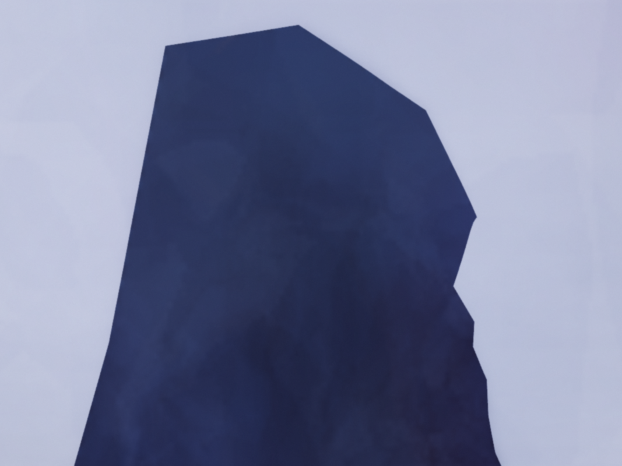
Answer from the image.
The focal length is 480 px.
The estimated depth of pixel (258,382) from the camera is 11.7 cm.
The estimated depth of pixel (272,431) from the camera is 11.3 cm.
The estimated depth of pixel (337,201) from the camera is 12.6 cm.
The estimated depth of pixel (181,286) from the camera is 12.7 cm.
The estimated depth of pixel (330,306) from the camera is 12.0 cm.
